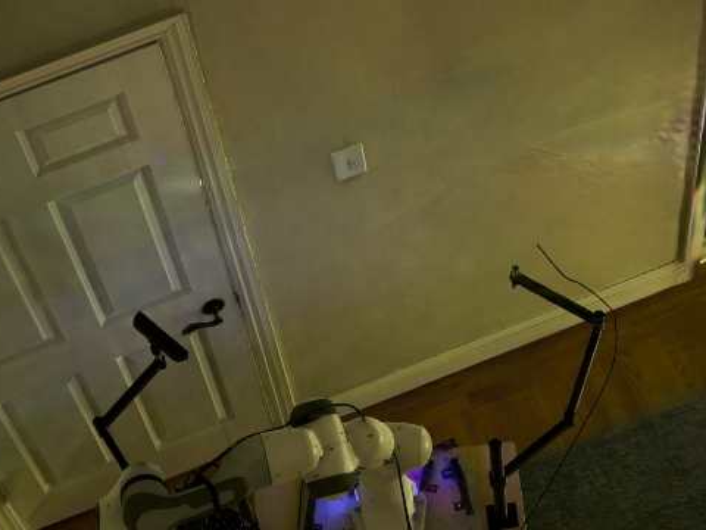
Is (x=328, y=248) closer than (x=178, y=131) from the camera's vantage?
No

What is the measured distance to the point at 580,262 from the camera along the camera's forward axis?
17.870 ft

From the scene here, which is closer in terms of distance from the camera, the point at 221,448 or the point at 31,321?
the point at 31,321

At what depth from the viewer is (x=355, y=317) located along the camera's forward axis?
5203mm

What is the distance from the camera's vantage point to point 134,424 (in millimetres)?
5234

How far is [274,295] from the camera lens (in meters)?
4.941

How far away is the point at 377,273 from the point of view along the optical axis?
5.048 m

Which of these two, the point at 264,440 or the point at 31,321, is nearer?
the point at 264,440

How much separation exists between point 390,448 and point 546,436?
0.465 meters

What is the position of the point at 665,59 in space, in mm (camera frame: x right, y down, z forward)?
(795, -522, 4718)

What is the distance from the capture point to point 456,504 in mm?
4497

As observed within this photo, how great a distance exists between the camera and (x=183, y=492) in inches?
145.85

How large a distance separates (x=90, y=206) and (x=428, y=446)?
963 millimetres

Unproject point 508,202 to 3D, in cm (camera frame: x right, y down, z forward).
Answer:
(42.0, -16.9, 500.3)

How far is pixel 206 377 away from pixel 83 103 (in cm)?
138.7

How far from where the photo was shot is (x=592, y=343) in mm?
4382

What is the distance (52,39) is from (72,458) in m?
1.814
